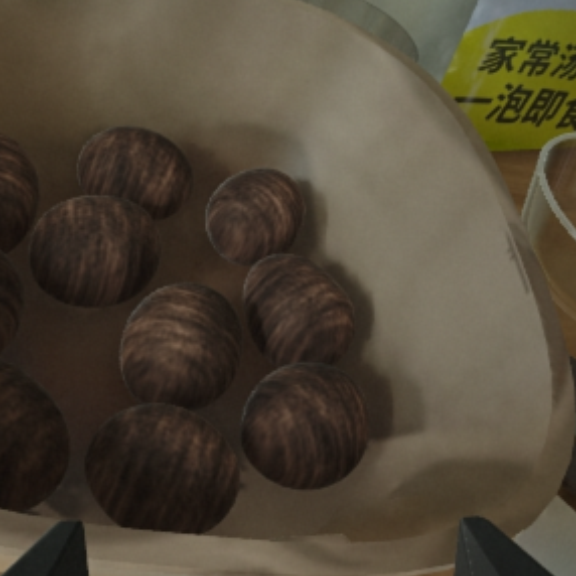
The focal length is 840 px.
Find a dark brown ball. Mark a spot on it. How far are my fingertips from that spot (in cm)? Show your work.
Where the fingertips would meet: pixel (271, 559), depth ≈ 10.3 cm
Dark brown ball: pixel (188, 337), depth ≈ 27.6 cm
Forward = object depth - fingertip depth = 27.6 - 10.3 = 17.3 cm
Right of the fingertips ≈ -2.6 cm
Down from the fingertips ≈ 0.0 cm
Straight-line distance = √(forward² + right² + down²) = √(17.3² + (-2.6)² + 0.0²) = 17.5 cm
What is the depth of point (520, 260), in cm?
28.1
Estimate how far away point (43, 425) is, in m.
0.235
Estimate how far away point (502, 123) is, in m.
0.497
